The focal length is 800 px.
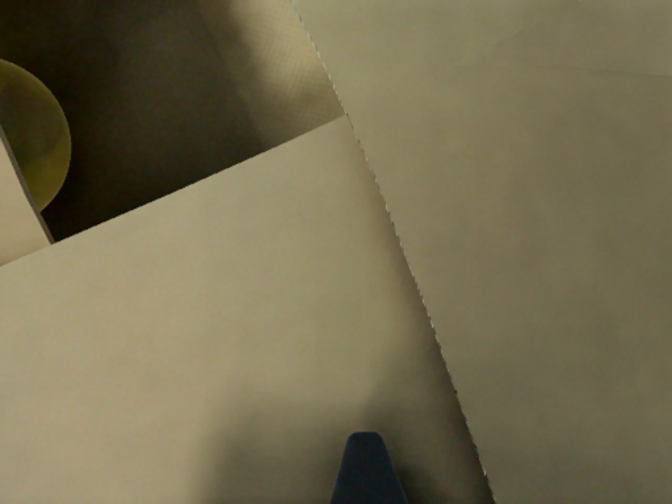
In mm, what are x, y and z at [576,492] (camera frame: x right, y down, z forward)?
(37, 37, 124)

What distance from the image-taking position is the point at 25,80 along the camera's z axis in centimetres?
21.8

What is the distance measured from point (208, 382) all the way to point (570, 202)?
0.067 m

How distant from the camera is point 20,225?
13.8 centimetres

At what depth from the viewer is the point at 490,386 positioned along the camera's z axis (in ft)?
0.413

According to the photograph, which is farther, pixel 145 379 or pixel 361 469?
pixel 145 379

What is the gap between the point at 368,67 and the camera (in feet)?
0.454

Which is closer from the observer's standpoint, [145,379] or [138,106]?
[145,379]

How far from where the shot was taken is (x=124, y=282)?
0.135 meters

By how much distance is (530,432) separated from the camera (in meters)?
0.125

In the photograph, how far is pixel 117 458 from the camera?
13.2 centimetres

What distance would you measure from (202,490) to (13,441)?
3.2 cm

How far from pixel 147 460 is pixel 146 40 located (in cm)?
16.7

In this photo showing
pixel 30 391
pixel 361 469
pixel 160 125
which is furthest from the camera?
pixel 160 125

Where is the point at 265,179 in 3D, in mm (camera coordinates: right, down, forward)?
(-12, -12, 136)

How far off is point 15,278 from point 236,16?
15.2 centimetres

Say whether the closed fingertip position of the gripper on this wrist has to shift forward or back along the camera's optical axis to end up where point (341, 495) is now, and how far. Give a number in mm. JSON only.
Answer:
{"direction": "back", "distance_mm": 20}

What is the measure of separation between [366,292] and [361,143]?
25 mm

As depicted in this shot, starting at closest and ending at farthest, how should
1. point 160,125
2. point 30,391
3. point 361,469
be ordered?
point 361,469, point 30,391, point 160,125

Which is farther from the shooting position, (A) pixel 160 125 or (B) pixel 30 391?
(A) pixel 160 125

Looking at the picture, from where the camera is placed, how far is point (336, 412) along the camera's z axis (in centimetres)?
13.2

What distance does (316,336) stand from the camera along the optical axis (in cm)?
13.3

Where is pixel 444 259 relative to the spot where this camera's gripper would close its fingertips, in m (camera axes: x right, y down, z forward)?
(0.013, -0.031, 0.003)

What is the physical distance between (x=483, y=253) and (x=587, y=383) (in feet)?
0.086

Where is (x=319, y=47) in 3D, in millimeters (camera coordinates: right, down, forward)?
(-3, -36, 140)

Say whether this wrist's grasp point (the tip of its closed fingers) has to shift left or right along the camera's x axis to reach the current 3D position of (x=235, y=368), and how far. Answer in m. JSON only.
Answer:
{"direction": "left", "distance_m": 0.021}

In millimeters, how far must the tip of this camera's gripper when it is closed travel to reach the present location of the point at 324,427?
8
